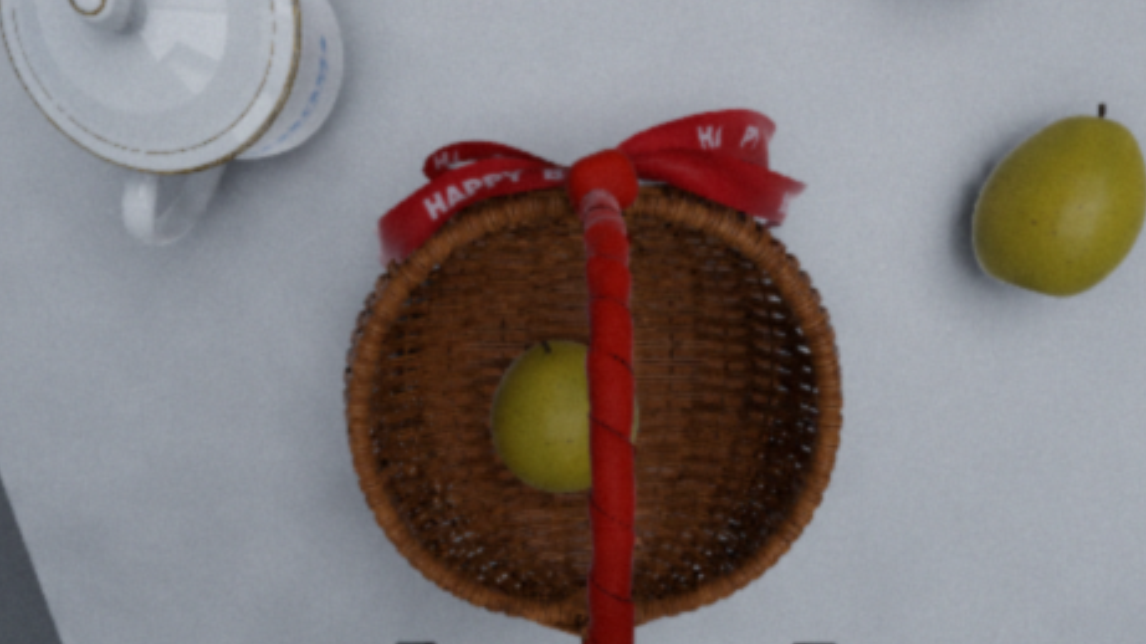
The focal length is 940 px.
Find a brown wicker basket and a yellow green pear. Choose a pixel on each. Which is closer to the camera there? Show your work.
Brown wicker basket: pixel (650, 292), depth ≈ 39.2 cm
Yellow green pear: pixel (1077, 230), depth ≈ 34.3 cm
Comparison: 34.3 < 39.2
Answer: yellow green pear
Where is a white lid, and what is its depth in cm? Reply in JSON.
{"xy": [123, 68], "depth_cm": 27.5}
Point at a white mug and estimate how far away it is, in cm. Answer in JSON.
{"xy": [321, 26], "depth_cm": 33.7}
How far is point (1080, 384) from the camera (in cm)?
41.6
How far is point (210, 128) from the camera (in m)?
0.289
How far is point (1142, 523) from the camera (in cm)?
43.5
